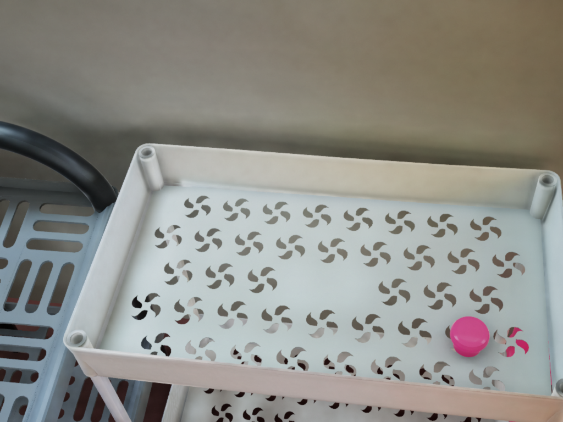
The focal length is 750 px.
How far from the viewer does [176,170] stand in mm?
706

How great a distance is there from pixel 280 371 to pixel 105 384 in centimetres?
16.7

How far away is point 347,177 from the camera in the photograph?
0.677 m

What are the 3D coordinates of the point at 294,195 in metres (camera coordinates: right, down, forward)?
(0.013, -0.014, 0.700)

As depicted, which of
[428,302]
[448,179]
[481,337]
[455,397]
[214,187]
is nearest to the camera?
[455,397]

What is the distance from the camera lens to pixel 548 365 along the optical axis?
575mm

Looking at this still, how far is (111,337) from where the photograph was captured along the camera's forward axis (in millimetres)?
618

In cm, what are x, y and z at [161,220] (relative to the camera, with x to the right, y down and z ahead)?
(-11.1, 0.8, 69.2)

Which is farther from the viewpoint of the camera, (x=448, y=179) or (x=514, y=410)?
(x=448, y=179)

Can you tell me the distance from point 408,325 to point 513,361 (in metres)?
0.085

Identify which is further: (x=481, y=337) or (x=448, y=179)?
(x=448, y=179)

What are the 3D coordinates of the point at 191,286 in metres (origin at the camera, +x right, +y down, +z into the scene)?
(-0.077, 0.065, 0.644)

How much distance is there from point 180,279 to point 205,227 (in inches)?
2.33

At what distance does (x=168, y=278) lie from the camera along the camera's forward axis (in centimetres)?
65.1

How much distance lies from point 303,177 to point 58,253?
9.09 inches

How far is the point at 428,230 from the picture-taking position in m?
0.664

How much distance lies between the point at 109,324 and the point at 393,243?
25.3cm

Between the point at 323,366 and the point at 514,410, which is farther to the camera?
the point at 323,366

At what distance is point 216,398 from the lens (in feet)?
2.912

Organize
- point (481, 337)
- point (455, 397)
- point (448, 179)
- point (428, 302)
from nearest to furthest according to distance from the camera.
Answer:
point (455, 397) < point (481, 337) < point (428, 302) < point (448, 179)

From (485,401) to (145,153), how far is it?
36.7cm

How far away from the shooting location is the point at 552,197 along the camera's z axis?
0.642m

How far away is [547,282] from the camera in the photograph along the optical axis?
0.619 meters
